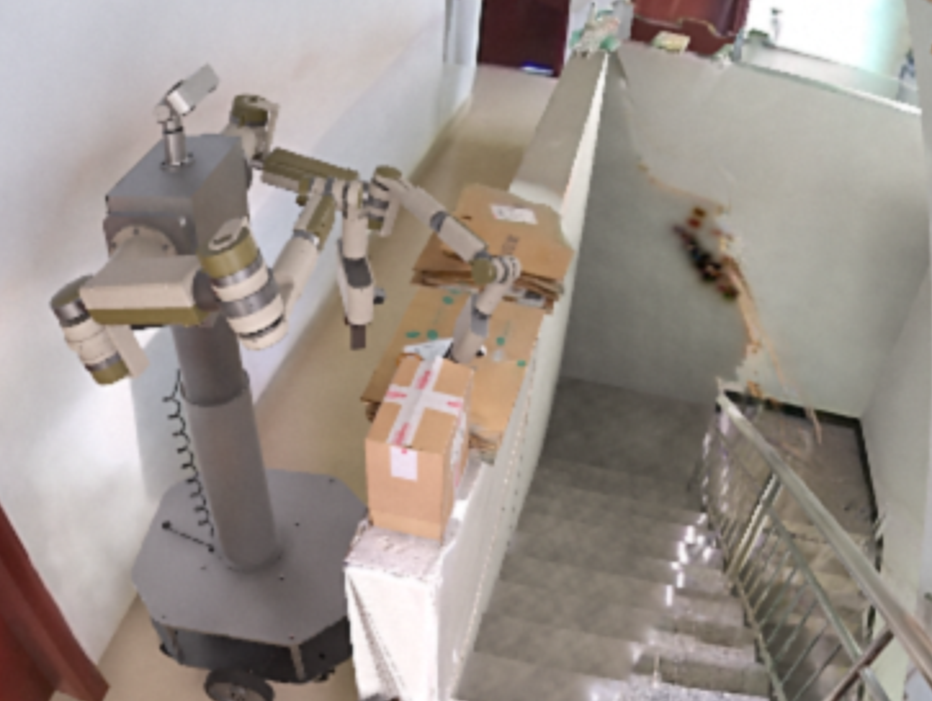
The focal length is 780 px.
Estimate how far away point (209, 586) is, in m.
1.91
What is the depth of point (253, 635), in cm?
181.6
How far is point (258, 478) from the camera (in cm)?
180.1
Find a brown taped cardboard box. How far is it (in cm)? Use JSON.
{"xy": [400, 478], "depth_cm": 138.5}
